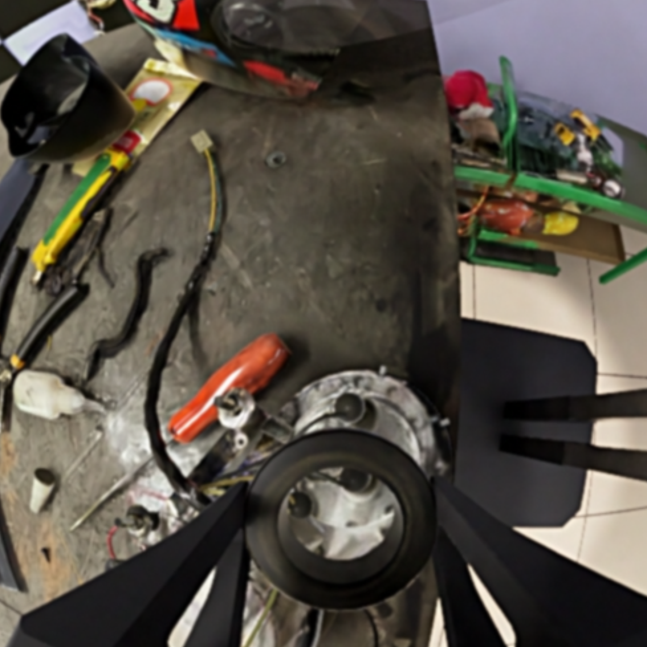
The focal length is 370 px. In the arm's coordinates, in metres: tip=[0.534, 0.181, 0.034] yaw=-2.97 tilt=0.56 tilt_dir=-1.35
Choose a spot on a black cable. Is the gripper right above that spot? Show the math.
Black cable: at (183, 483)
Spot straight below the gripper: (343, 468)
Offset right in the image ~ -0.072 m
Offset up in the image ~ -0.008 m
Image right, in the arm's axes = (cos(yaw), sin(yaw)) = (cos(-2.97), sin(-2.97)) = (-0.985, -0.171)
Image up, in the arm's axes = (-sin(yaw), cos(yaw)) = (0.171, -0.985)
Move = offset right * image right + offset up * image up = -0.072 * (-0.985, -0.171) + (-0.008) * (0.171, -0.985) = (0.070, 0.020) m
New position = tip + move = (0.534, 0.181) + (0.070, 0.020) = (0.604, 0.201) m
Distance to move = sqrt(0.070**2 + 0.020**2) = 0.073 m
Lined up (within 0.02 m)? 0.073 >= 0.02, so no
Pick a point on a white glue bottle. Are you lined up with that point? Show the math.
White glue bottle: at (52, 395)
Spot straight below the gripper: (343, 468)
Offset right in the image ~ -0.222 m
Offset up in the image ~ 0.034 m
Image right, in the arm's axes = (cos(yaw), sin(yaw)) = (cos(-2.97), sin(-2.97)) = (-0.985, -0.171)
Image up, in the arm's axes = (-sin(yaw), cos(yaw)) = (0.171, -0.985)
Move = offset right * image right + offset up * image up = -0.222 * (-0.985, -0.171) + 0.034 * (0.171, -0.985) = (0.224, 0.004) m
New position = tip + move = (0.534, 0.181) + (0.224, 0.004) = (0.758, 0.185) m
Distance to move = sqrt(0.224**2 + 0.004**2) = 0.224 m
Lined up (within 0.02 m)? 0.224 >= 0.02, so no
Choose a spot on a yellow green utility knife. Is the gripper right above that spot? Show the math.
Yellow green utility knife: at (44, 251)
Spot straight below the gripper: (343, 468)
Offset right in the image ~ -0.260 m
Offset up in the image ~ 0.161 m
Image right, in the arm's axes = (cos(yaw), sin(yaw)) = (cos(-2.97), sin(-2.97)) = (-0.985, -0.171)
Image up, in the arm's axes = (-sin(yaw), cos(yaw)) = (0.171, -0.985)
Move = offset right * image right + offset up * image up = -0.260 * (-0.985, -0.171) + 0.161 * (0.171, -0.985) = (0.284, -0.114) m
New position = tip + move = (0.534, 0.181) + (0.284, -0.114) = (0.818, 0.067) m
Distance to move = sqrt(0.284**2 + (-0.114)**2) = 0.306 m
Lined up (within 0.02 m)? 0.306 >= 0.02, so no
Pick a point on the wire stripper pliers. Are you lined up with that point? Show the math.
Wire stripper pliers: at (4, 374)
Spot straight below the gripper: (343, 468)
Offset right in the image ~ -0.302 m
Offset up in the image ~ 0.052 m
Image right, in the arm's axes = (cos(yaw), sin(yaw)) = (cos(-2.97), sin(-2.97)) = (-0.985, -0.171)
Image up, in the arm's axes = (-sin(yaw), cos(yaw)) = (0.171, -0.985)
Move = offset right * image right + offset up * image up = -0.302 * (-0.985, -0.171) + 0.052 * (0.171, -0.985) = (0.306, 0.000) m
New position = tip + move = (0.534, 0.181) + (0.306, 0.000) = (0.840, 0.181) m
Distance to move = sqrt(0.306**2 + 0.000**2) = 0.306 m
Lined up (within 0.02 m)? 0.306 >= 0.02, so no
